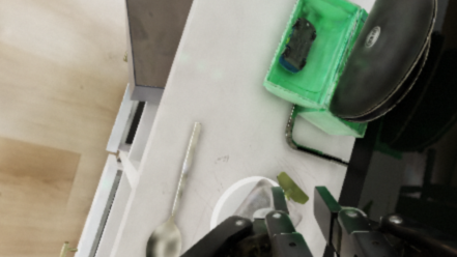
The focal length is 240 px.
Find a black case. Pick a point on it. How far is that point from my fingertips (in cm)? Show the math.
Where the fingertips would meet: pixel (297, 200), depth: about 16.6 cm
Black case: pixel (365, 98), depth: about 26.4 cm
Forward = object depth - fingertip depth = 26.4 - 16.6 = 9.8 cm
Right of the fingertips: about 9.1 cm
Down from the fingertips: about -9.4 cm
Straight-line distance = sqrt(forward^2 + right^2 + down^2) = sqrt(9.8^2 + 9.1^2 + (-9.4)^2) = 16.3 cm
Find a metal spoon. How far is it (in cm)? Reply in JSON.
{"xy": [164, 243], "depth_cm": 26.6}
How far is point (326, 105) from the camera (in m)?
0.29
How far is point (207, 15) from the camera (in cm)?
26.8
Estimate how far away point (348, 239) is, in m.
0.10
